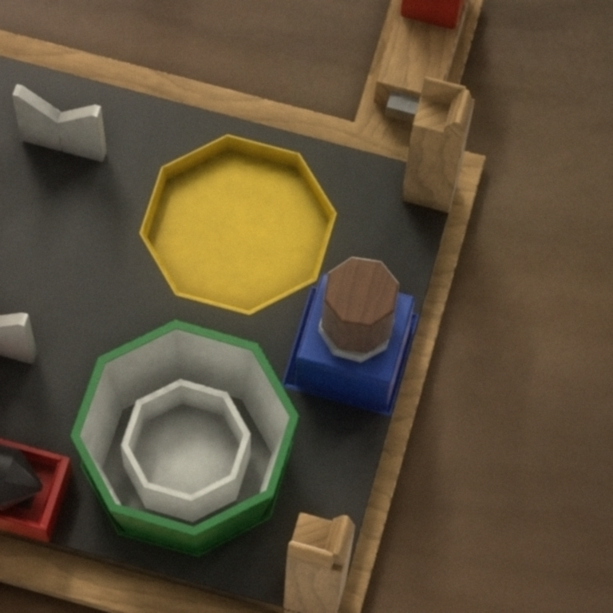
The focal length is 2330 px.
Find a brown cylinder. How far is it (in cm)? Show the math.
Location: (356, 308)
Endpoints: (323, 299), (395, 310)
Span in the image = √((395 - 323)² + (310 - 299)²) = 73 px
True span ≈ 2.0 cm
Distance = focal length · true span / span in the image = 2330 · 2.0 / 73 = 63.8 cm
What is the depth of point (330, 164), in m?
0.707
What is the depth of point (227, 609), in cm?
66.2
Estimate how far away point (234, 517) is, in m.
0.640
